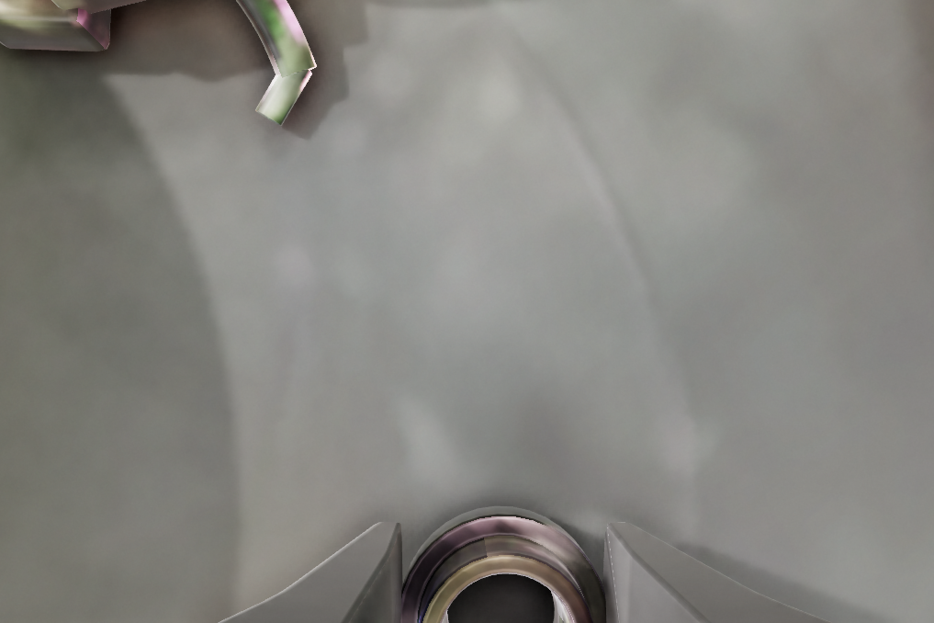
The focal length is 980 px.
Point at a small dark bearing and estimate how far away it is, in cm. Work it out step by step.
Pixel: (480, 548)
Edge pixels: (410, 564), (592, 564)
Apparent size = 592 - 410 = 182 px
Actual size: about 2.1 cm
Distance = focal length * actual size / apparent size = 980 * 2.1 / 182 = 11.3 cm
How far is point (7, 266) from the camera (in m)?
0.13
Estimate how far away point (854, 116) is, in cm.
13.2
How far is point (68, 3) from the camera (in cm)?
12.0
